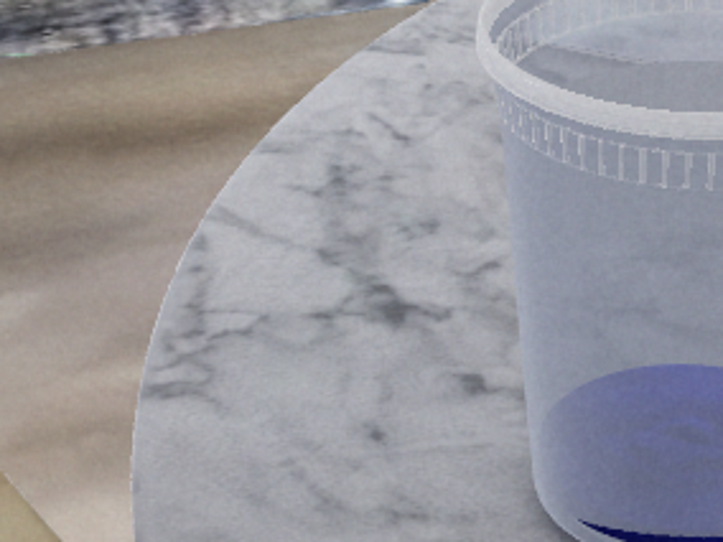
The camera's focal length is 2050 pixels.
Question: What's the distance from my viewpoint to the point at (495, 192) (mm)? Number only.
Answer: 738

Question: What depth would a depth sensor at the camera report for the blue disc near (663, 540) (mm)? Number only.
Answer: 533

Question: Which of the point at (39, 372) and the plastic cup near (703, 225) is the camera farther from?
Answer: point at (39, 372)

